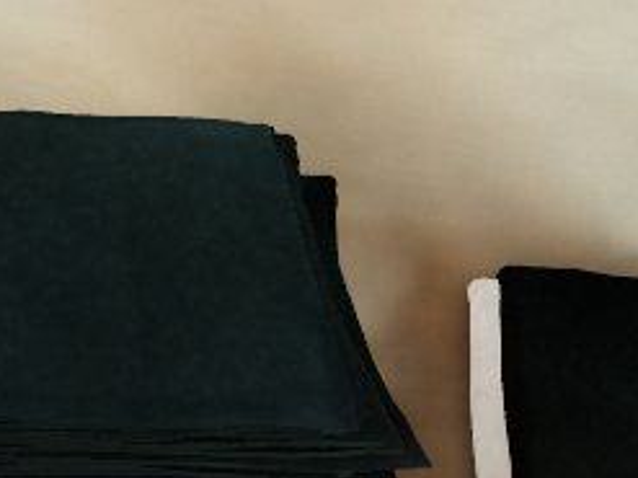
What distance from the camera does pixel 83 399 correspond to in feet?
0.861

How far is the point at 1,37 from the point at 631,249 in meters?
0.380

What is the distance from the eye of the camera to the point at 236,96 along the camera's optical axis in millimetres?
521

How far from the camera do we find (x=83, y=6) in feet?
1.851

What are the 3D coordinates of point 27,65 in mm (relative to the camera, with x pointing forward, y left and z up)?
(519, 175, 104)

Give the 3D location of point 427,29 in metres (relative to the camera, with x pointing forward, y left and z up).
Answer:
(0.586, -0.068, 0.134)

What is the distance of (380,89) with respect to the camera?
0.541 meters

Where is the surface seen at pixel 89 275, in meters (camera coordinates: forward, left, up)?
(0.301, 0.079, -0.012)

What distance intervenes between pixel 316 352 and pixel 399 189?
0.633 ft

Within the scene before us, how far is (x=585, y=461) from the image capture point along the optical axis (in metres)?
0.352

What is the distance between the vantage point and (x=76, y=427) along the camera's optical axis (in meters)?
0.260

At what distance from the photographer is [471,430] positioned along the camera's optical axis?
393 millimetres

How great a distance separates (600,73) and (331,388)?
0.353 metres

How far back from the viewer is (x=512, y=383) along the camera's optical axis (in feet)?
1.240

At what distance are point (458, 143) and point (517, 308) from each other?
0.444 feet

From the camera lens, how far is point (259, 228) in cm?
34.3
